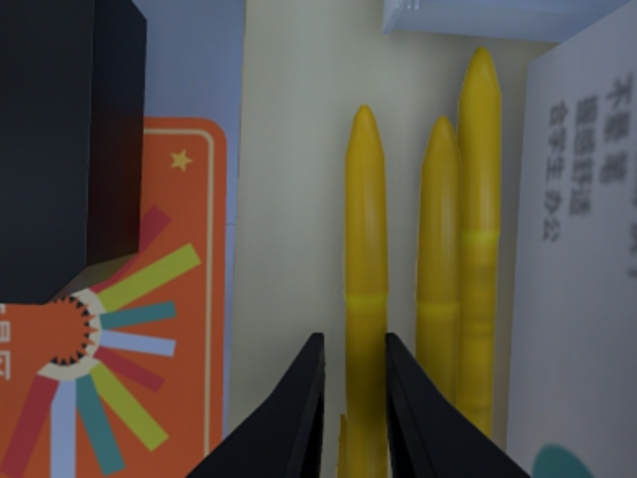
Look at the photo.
The spot at pixel <460, 108> is located 7.4 cm from the end effector's fingertips.
Only counting the approach direction, the spot at pixel <483, 139> is forward of the fingertip plane by 2.1 cm.
The gap between the jaw tips and the spot at pixel <461, 150> is about 6.3 cm.
The TCP must translate sideways to align with the spot at pixel <483, 139>, by 3.3 cm right.
Going by the hand-eye camera, the hand must shift toward the spot at pixel <483, 139> up.
